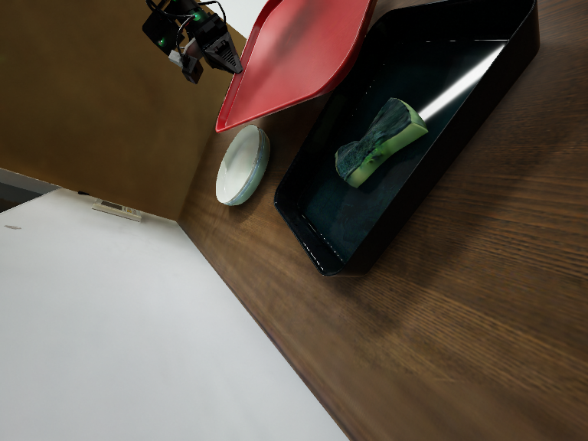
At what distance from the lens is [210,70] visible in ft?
3.369

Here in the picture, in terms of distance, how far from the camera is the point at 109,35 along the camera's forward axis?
84.7 cm

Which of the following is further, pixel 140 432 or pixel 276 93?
pixel 276 93

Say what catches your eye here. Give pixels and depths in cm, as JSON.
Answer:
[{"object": "red tray", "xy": [282, 39], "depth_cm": 46.3}, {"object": "white plate", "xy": [245, 158], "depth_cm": 60.4}]

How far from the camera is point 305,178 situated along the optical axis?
0.385 metres

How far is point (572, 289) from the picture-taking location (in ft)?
0.512

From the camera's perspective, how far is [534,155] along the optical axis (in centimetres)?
19.1

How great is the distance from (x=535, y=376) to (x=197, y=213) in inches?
32.56

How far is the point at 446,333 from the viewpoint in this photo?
0.654ft

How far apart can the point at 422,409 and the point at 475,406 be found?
0.124 feet

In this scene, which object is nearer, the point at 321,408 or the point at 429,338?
the point at 429,338

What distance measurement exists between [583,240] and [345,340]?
0.194 m

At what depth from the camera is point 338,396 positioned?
25.4 cm

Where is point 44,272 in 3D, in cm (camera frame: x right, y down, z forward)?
(-29.3, 6.1, 31.3)

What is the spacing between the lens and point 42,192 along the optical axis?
2.740ft

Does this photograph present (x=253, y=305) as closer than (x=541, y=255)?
No

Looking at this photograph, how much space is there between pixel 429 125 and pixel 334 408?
0.285 metres

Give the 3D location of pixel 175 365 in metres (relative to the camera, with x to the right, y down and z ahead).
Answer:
(-0.107, 0.132, 0.242)
